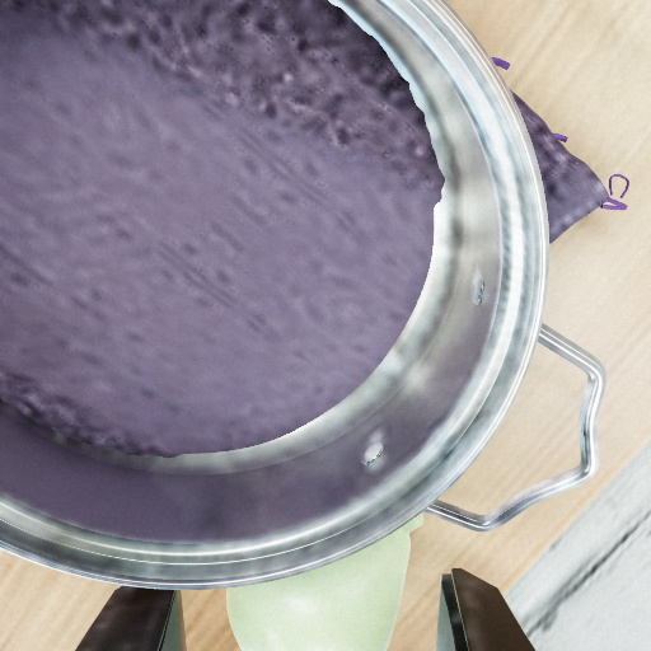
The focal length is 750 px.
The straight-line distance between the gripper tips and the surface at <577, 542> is sixty-four millimetres.
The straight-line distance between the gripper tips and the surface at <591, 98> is one hundred ten millimetres.
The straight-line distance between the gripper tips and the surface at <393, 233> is seventy-seven millimetres.
